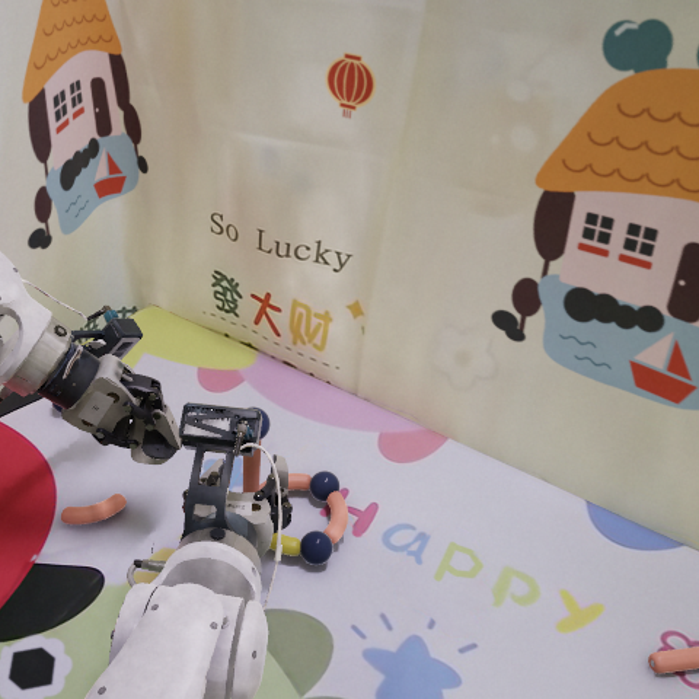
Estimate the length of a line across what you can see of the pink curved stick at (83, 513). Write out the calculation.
Actual size ≈ 7.0 cm
Endpoints: (61, 520), (126, 502)
Size in the image = √((126 − 61)² + (520 − 502)²) = 67 px
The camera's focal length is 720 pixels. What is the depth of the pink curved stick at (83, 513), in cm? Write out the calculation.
Depth = focal length × actual size ÷ size in the image = 720 × 7.0 ÷ 67 = 75.2 cm
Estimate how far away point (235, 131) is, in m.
0.92
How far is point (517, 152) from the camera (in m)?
0.75
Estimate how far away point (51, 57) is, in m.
0.86
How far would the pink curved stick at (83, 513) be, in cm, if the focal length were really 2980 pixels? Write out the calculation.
Depth = focal length × actual size ÷ size in the image = 2980 × 7.0 ÷ 67 = 311.3 cm
